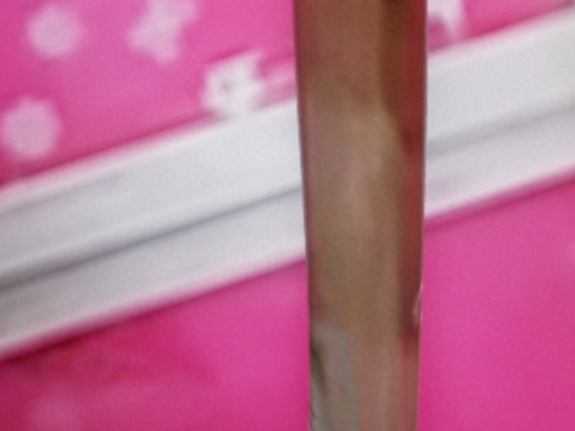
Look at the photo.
What's the camera depth reading for the spot at pixel [346, 413], in centimeters? 13.0 centimeters
What's the camera depth reading for the spot at pixel [424, 107], in centimeters? 13.5 centimeters
What's the camera depth reading for the spot at pixel [360, 173], in centimeters? 12.9 centimeters
What's the camera depth reading for the spot at pixel [326, 197], in centimeters? 13.2 centimeters
What's the camera depth reading for the spot at pixel [416, 58], in centimeters? 13.1 centimeters
What's the camera depth reading for the spot at pixel [333, 9], in centimeters? 12.9 centimeters
what is distance of the spot at pixel [387, 306] to the camera
Use centimeters. 13.0 centimeters
